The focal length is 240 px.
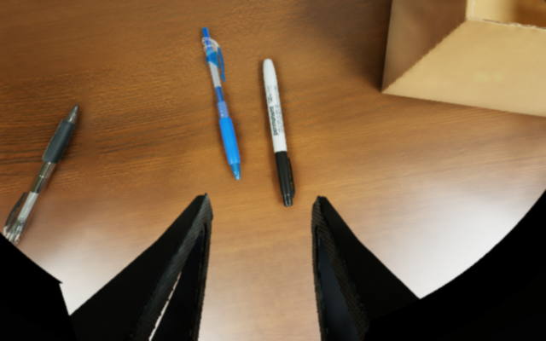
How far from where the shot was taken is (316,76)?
23.2 cm

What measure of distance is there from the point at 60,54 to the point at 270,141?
219 mm

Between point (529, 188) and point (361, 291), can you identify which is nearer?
point (361, 291)

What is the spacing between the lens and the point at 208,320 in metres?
0.217

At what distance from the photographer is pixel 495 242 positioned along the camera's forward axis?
0.221 m

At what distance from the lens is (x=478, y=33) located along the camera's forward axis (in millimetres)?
138

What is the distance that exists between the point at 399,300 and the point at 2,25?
1.260 ft

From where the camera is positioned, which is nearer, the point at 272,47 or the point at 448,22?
the point at 448,22

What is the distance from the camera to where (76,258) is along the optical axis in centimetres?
22.1

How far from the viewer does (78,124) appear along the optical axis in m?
0.230

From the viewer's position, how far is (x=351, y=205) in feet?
0.734

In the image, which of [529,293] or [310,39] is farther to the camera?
[310,39]

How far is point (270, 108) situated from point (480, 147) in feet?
0.652

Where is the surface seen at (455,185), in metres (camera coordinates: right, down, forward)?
(0.167, 0.014, 0.225)

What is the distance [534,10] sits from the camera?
0.234 m

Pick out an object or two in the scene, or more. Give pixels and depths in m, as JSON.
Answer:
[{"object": "blue pen", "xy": [233, 158], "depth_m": 0.216}]

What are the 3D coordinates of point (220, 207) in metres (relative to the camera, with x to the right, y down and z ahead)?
(-0.048, 0.034, 0.224)

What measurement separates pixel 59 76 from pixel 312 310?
322mm
